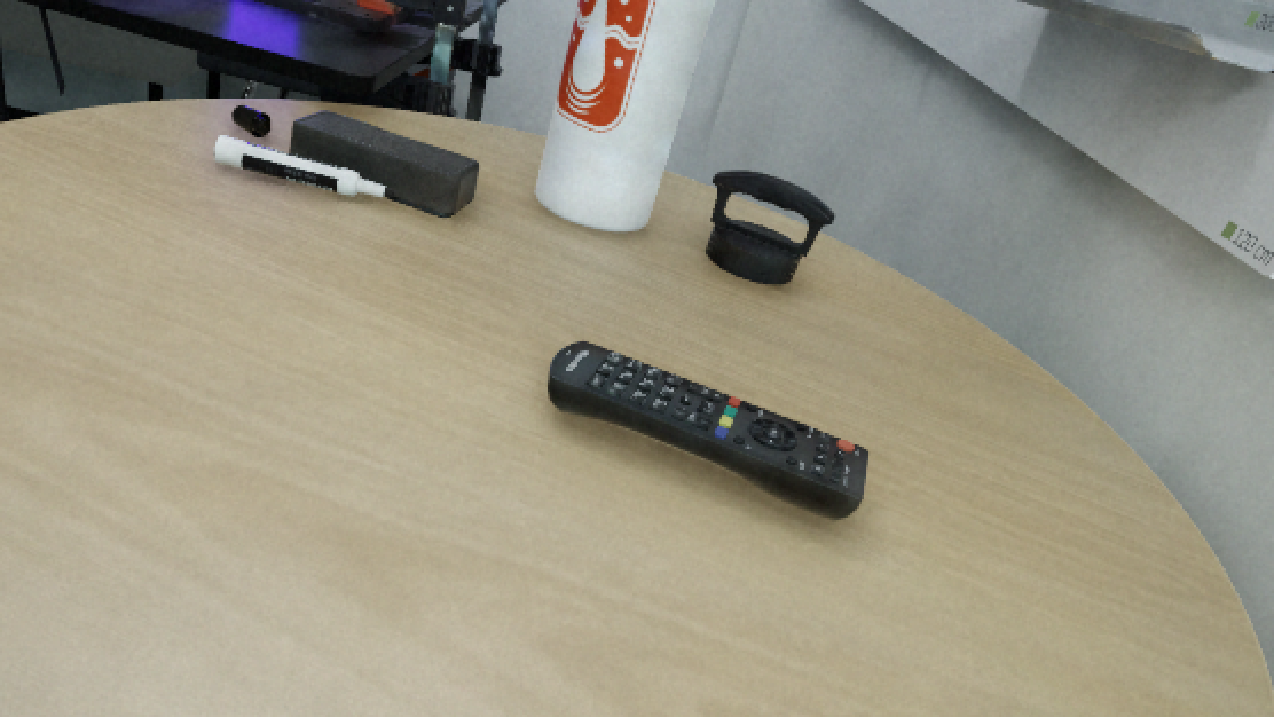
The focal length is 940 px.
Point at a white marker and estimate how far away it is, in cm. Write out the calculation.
Location: (308, 172)
Endpoints: (215, 147), (393, 196)
Span in the image = sqrt((393 - 215)^2 + (196 - 147)^2) = 185 px
Actual span: about 11.8 cm
Depth = focal length * actual span / span in the image = 940 * 11.8 / 185 = 60.0 cm
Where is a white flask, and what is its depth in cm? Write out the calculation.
Location: (608, 184)
Endpoints: (556, 90), (677, 120)
Span in the image = sqrt((677 - 556)^2 + (120 - 90)^2) = 125 px
Actual span: about 8.9 cm
Depth = focal length * actual span / span in the image = 940 * 8.9 / 125 = 66.9 cm
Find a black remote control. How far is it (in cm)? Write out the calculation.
Location: (750, 436)
Endpoints: (550, 365), (863, 490)
Span in the image = sqrt((863 - 550)^2 + (490 - 365)^2) = 337 px
Actual span: about 15.7 cm
Depth = focal length * actual span / span in the image = 940 * 15.7 / 337 = 43.8 cm
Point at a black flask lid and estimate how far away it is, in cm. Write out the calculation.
Location: (766, 264)
Endpoints: (735, 274), (783, 179)
Span in the image = sqrt((783 - 735)^2 + (274 - 179)^2) = 106 px
Actual span: about 7.5 cm
Depth = focal length * actual span / span in the image = 940 * 7.5 / 106 = 66.5 cm
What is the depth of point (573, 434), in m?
0.45
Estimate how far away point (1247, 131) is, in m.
0.55
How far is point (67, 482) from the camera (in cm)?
34.6
